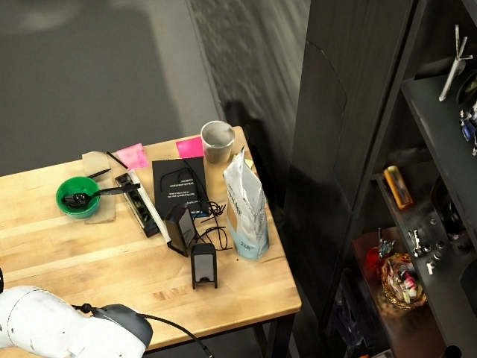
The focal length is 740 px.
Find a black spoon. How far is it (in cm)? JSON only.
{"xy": [82, 201], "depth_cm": 204.2}
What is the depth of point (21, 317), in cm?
127.8
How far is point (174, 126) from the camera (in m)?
3.461
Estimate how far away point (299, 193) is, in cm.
261.7
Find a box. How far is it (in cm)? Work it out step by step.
Location: (187, 189)
Edge pixels: (154, 191), (206, 186)
Span in pixels = sqrt((206 - 154)^2 + (191 - 186)^2) = 52 px
Physical span: about 14.4 cm
Distance = focal length * physical span / span in pixels = 740 * 14.4 / 52 = 204.9 cm
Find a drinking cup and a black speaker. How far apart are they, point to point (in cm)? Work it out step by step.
Drinking cup: pixel (217, 148), depth: about 202.6 cm
Black speaker: pixel (203, 253), depth: about 179.6 cm
Difference across the image: about 26.8 cm
Depth difference = 202.6 - 179.6 = 23.0 cm
Total distance = sqrt(difference across the image^2 + depth difference^2) = sqrt(26.8^2 + 23.0^2) = 35.3 cm
